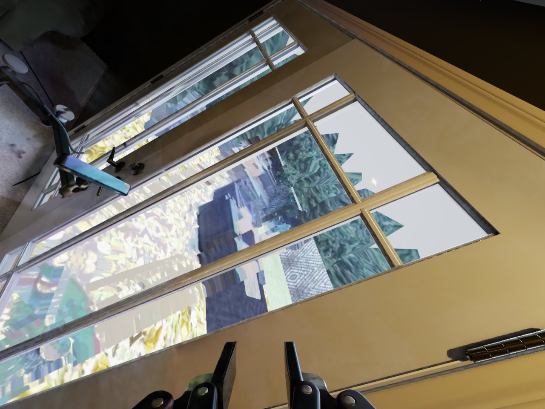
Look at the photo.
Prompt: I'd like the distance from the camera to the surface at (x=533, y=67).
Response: Its depth is about 0.456 m.

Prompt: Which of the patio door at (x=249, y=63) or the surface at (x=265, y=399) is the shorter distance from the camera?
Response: The surface at (x=265, y=399) is the nearer one.

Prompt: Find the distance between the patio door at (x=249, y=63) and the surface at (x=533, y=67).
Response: About 1.013 m apart.

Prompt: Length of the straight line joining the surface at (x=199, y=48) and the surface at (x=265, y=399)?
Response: They're about 1.851 m apart.

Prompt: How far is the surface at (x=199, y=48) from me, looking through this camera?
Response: Maybe 1.439 m.

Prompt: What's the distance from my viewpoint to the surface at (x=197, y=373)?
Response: That's 0.405 m.

